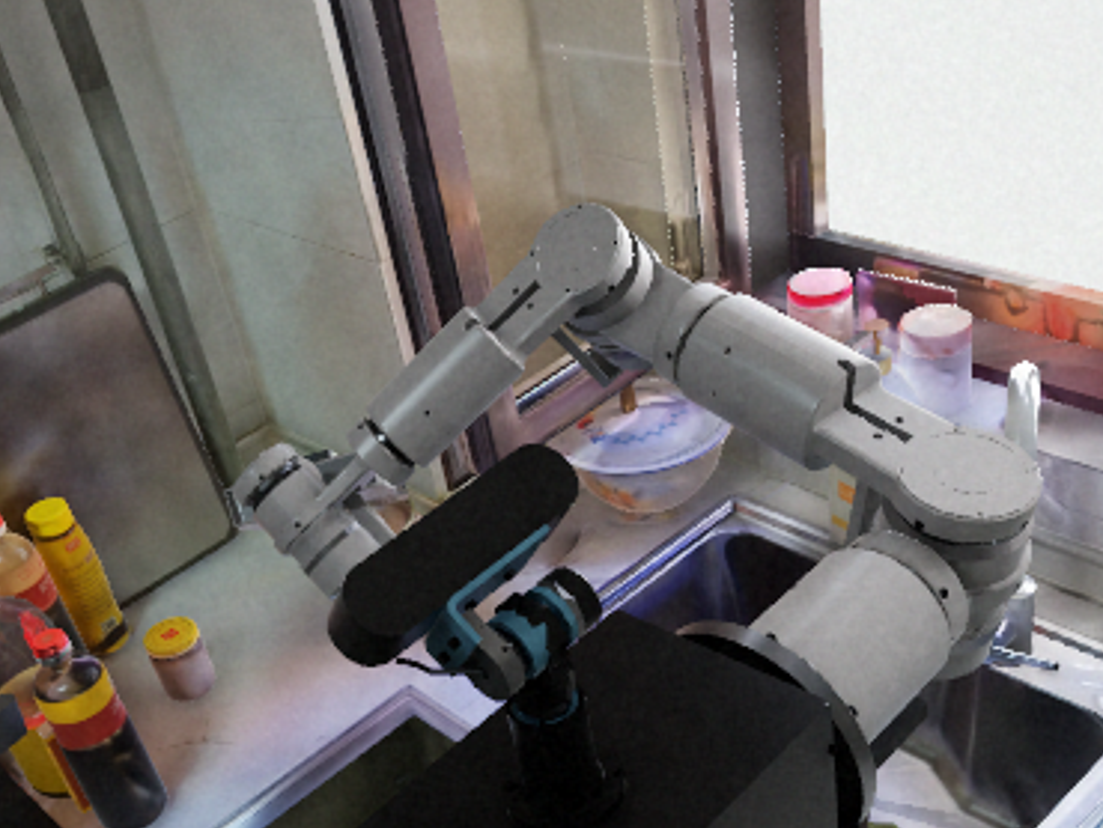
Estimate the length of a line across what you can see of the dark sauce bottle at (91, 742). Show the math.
Real size ≈ 8.0 cm
Endpoints: (64, 756), (134, 721)
Apparent size = √((134 − 64)² + (756 − 721)²) = 78 px
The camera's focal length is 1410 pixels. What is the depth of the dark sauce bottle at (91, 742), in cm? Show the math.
Distance = focal length × real size ÷ apparent size = 1410 × 8.0 ÷ 78 = 144.6 cm
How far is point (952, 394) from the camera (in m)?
1.615
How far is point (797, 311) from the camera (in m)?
1.709
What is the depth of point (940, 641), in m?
0.973
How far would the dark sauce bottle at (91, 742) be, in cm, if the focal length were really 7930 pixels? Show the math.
Distance = focal length × real size ÷ apparent size = 7930 × 8.0 ÷ 78 = 813.3 cm
